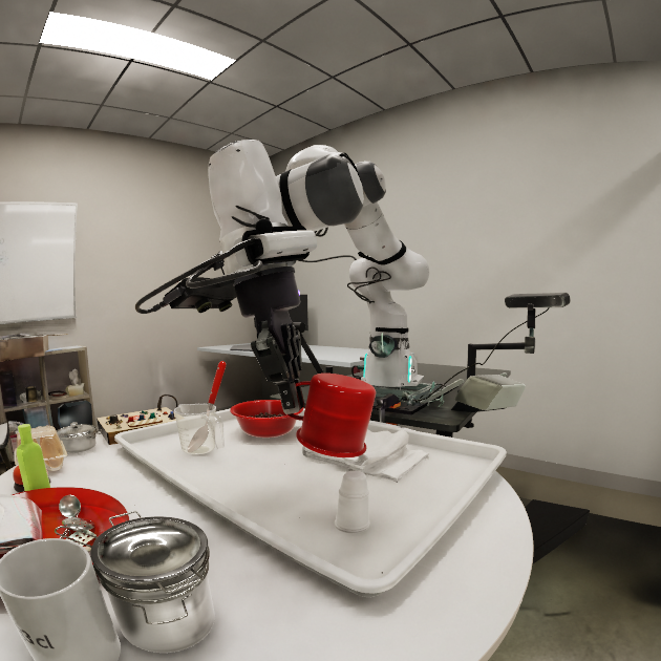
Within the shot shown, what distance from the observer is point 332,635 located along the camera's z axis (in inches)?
9.75

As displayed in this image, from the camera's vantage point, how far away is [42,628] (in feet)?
0.459

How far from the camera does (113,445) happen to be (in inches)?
27.27

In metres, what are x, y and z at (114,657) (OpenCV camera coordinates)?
(-0.164, 0.253, 0.180)

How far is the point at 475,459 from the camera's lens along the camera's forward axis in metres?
0.639

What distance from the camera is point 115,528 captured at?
0.846 ft

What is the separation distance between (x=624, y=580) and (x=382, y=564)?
1.511 metres

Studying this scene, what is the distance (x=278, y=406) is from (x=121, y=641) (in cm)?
68.1

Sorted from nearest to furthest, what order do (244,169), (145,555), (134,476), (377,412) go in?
1. (145,555)
2. (244,169)
3. (134,476)
4. (377,412)

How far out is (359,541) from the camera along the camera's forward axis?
1.283 ft

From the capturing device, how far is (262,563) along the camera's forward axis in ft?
1.151

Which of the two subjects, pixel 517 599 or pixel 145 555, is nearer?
pixel 145 555

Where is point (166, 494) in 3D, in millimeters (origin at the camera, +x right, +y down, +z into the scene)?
(-247, 247, 498)

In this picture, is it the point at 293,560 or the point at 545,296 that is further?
the point at 545,296

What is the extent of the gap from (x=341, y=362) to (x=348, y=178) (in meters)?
1.762

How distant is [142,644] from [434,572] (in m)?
0.296

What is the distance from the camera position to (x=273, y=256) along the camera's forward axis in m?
0.397
